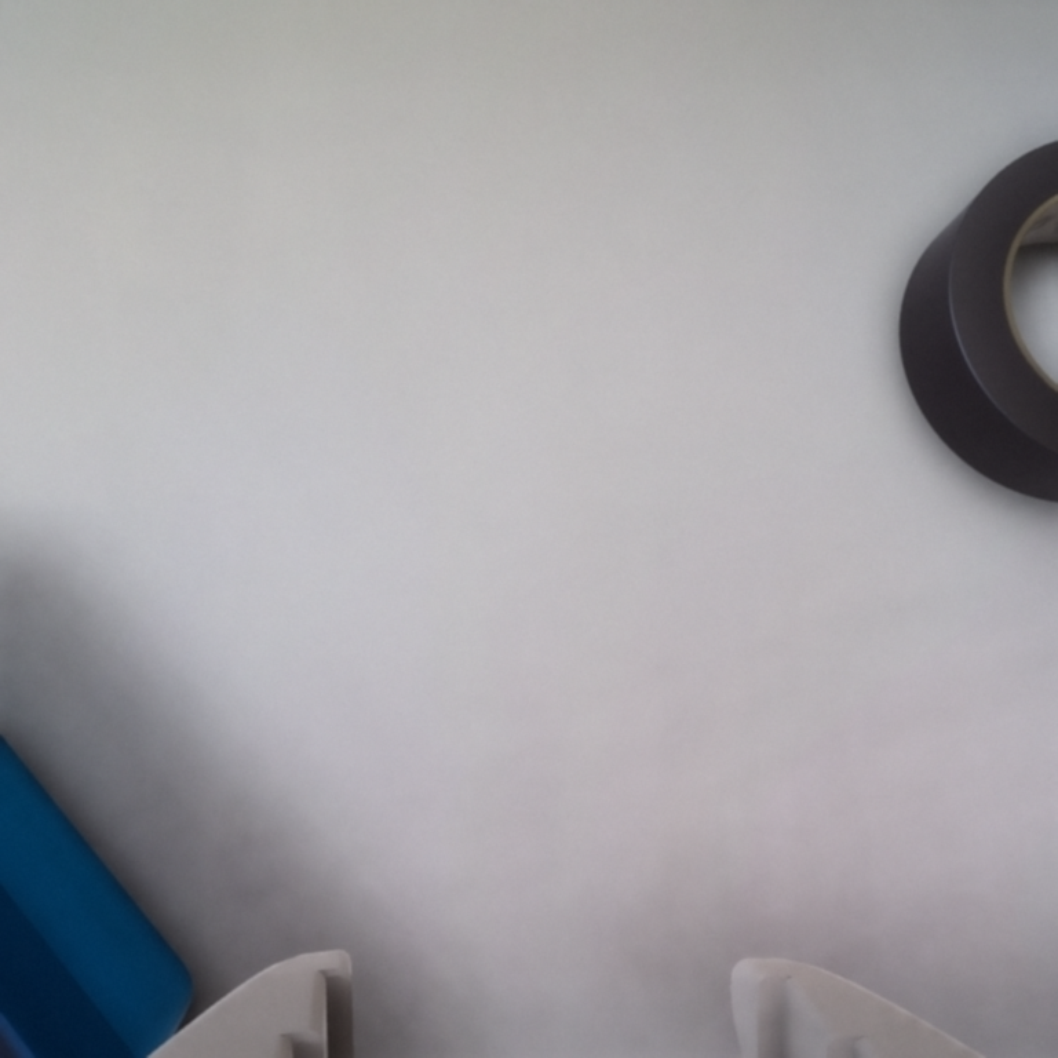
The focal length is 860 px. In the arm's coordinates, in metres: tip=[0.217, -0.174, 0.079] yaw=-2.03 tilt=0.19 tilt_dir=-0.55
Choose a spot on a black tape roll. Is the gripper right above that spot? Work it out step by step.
Black tape roll: at (958, 284)
Going straight down, the gripper lands at: (534, 845)
Offset right in the image ≈ 0.067 m
Offset up in the image ≈ 0.089 m
Image right, in the arm's axes = (cos(yaw), sin(yaw)) = (cos(-2.03), sin(-2.03)) = (-0.443, -0.896)
Image up, in the arm's axes = (-sin(yaw), cos(yaw)) = (0.896, -0.443)
Move = offset right × image right + offset up × image up = 0.067 × (-0.443, -0.896) + 0.089 × (0.896, -0.443) = (0.050, -0.099) m
Goal = tip + move = (0.217, -0.174) + (0.050, -0.099) = (0.267, -0.273) m
Length of the move = √(0.050² + (-0.099)²) = 0.111 m
Lined up (within 0.02 m)? 0.111 ≥ 0.02, so no
